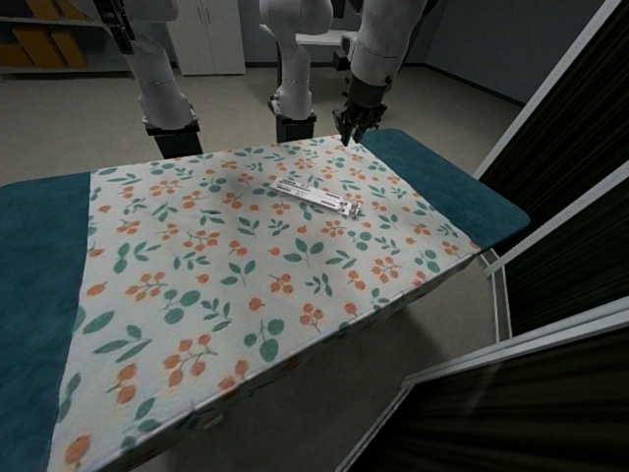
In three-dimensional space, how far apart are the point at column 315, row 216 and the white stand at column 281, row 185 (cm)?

15.5 centimetres

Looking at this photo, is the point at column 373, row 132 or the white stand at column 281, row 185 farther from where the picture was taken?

The point at column 373, row 132

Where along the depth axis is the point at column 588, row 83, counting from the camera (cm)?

92.8 centimetres

